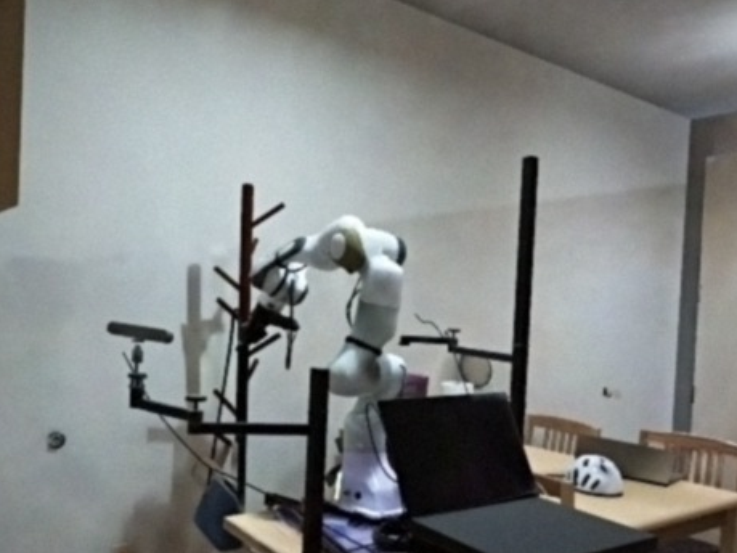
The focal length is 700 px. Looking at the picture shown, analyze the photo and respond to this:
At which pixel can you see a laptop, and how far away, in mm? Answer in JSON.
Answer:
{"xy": [463, 473], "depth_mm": 1470}

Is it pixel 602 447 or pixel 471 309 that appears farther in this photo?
pixel 471 309

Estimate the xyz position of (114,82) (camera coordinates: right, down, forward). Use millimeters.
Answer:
(-851, -644, 2368)

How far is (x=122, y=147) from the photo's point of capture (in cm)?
238.0

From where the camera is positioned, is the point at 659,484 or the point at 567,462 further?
the point at 567,462

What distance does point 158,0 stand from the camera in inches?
97.38

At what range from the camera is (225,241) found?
2.63m

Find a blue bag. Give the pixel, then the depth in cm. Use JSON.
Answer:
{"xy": [212, 500], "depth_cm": 219.9}

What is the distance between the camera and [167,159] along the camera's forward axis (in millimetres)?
2484

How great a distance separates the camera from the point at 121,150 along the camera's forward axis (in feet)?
7.80

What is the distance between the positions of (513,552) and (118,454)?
5.269ft

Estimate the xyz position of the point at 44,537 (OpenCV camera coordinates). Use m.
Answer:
(-1.054, 0.847, 2.180)

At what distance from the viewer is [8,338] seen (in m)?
2.13

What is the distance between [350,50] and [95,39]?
1084 millimetres

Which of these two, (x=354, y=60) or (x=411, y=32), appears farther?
(x=411, y=32)

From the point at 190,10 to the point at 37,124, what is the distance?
0.71 m

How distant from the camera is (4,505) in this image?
210.6cm

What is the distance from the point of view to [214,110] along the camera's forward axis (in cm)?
260.5

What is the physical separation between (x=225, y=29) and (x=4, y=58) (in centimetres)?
221.4

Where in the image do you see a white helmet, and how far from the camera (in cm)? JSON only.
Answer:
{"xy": [604, 483], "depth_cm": 237.0}
